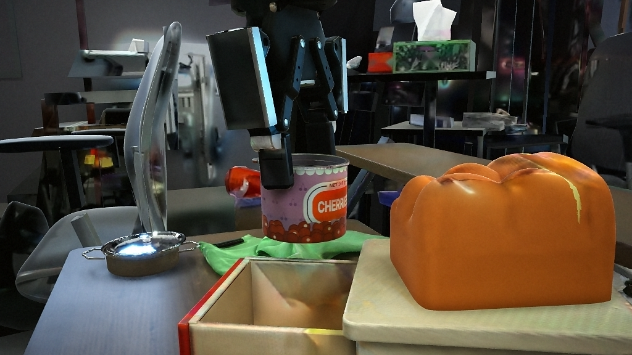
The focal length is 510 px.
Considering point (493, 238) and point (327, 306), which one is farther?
point (327, 306)

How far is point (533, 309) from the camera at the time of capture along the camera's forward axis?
0.879 feet

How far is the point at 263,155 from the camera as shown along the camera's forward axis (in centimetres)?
34.4

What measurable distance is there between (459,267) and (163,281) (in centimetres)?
44.2

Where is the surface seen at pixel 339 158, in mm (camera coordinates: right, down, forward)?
(18, -15, 390)

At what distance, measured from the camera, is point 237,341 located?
0.292 metres

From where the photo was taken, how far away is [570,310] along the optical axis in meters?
0.266

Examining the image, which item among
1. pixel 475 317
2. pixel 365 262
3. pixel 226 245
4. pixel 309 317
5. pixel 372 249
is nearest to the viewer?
pixel 475 317

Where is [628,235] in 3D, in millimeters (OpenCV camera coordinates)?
(204, 38, 335)

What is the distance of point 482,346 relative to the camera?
0.250 meters

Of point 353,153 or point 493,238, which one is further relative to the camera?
point 353,153

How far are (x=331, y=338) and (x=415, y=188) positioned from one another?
0.327ft

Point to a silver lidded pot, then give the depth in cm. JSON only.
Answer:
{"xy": [162, 243], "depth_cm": 65.8}

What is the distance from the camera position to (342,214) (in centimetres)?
36.9

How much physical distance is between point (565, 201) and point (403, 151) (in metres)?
0.511

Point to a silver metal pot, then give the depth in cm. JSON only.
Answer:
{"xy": [151, 260], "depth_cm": 62.9}

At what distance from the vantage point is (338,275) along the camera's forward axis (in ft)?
1.277

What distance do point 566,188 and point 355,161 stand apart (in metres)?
0.472

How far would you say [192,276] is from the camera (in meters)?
0.632
